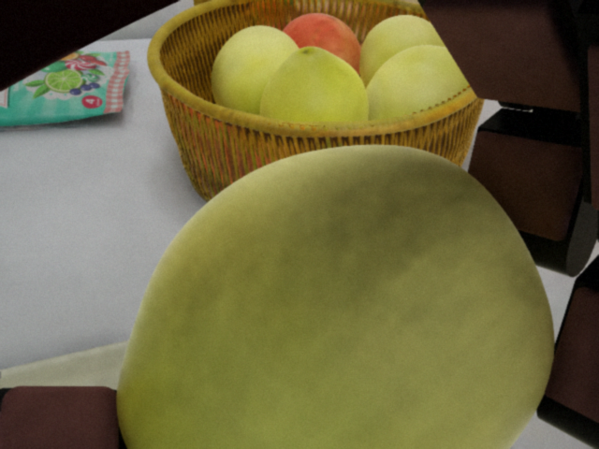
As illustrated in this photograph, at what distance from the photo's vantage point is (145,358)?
102mm

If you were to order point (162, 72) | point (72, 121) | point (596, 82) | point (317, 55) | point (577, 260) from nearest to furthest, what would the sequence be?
point (596, 82)
point (577, 260)
point (162, 72)
point (317, 55)
point (72, 121)

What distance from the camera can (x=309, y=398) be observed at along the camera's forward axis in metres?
0.085

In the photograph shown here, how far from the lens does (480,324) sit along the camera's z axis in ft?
0.296

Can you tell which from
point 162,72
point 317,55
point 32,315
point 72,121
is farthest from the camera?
point 72,121

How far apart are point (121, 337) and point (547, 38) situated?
252 millimetres

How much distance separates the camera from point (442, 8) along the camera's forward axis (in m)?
0.104

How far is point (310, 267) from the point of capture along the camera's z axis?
0.089 metres

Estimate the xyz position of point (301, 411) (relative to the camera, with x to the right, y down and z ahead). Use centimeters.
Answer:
(0.0, 2.7, 8.6)

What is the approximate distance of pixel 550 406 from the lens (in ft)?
0.354

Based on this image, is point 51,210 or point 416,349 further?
point 51,210

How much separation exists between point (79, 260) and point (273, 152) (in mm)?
129

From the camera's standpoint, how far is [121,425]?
111 millimetres

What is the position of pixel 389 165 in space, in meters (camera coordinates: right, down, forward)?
(0.016, -0.010, 0.103)

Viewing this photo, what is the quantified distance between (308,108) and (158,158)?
0.434 feet

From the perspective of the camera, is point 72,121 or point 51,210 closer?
point 51,210

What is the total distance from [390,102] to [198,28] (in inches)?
6.19

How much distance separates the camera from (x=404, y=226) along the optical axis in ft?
0.304

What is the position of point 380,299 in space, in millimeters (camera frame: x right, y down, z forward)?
(12, 11, 87)

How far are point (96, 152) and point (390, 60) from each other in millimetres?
223

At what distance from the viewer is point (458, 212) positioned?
0.096 meters

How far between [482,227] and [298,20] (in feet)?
1.383
